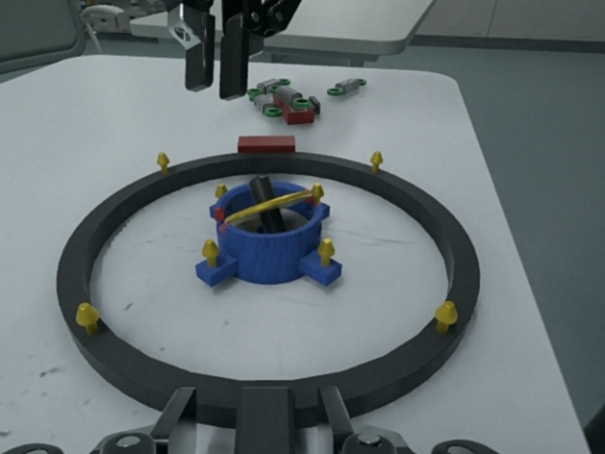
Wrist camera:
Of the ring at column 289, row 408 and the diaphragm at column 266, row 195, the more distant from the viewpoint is the diaphragm.
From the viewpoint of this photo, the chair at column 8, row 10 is 1421 mm away.
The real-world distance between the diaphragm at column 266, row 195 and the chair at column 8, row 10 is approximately 1707 mm.
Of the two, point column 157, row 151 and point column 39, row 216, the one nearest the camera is point column 39, row 216.
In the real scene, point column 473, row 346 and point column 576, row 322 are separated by 1283 mm, point to point.
